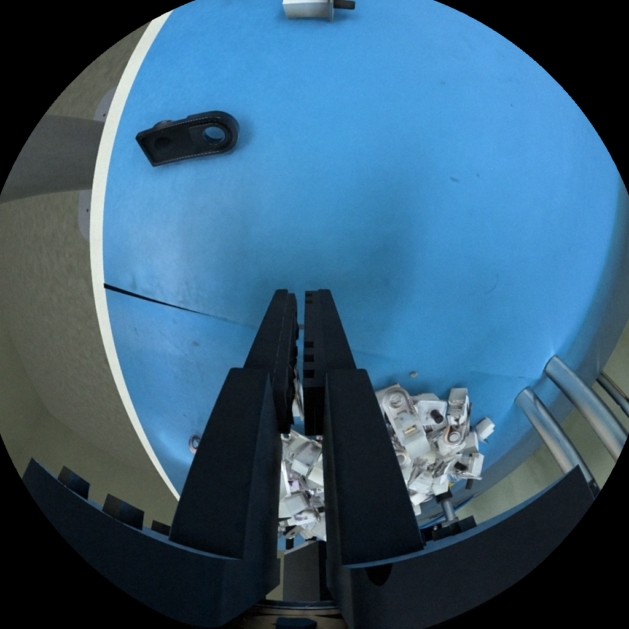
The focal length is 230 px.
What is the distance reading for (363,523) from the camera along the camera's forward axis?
0.01 meters

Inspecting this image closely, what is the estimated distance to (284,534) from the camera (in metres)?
0.32

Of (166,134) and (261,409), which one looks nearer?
(261,409)

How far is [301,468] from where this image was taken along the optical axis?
0.13 meters

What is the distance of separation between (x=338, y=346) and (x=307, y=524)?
9.13 inches

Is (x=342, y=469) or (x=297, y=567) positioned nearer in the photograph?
(x=342, y=469)

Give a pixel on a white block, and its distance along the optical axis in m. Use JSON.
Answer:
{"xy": [406, 418], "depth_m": 0.111}

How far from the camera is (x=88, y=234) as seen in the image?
486mm

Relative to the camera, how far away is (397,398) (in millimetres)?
127

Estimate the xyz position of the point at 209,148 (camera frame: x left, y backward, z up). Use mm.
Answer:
(45, -74, 70)

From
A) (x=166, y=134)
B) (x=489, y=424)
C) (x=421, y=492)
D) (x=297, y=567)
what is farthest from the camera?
(x=297, y=567)

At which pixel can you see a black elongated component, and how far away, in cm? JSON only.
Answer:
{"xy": [163, 139], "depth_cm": 6.7}

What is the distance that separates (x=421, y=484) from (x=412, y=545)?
17.2 centimetres

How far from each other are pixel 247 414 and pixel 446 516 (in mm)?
407

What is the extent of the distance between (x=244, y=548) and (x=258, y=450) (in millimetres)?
12

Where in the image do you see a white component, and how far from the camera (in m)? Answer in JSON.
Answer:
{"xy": [457, 412], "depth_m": 0.128}

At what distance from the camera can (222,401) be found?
2.7cm

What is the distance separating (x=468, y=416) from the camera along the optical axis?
132 mm

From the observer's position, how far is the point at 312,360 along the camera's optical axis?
0.142 feet
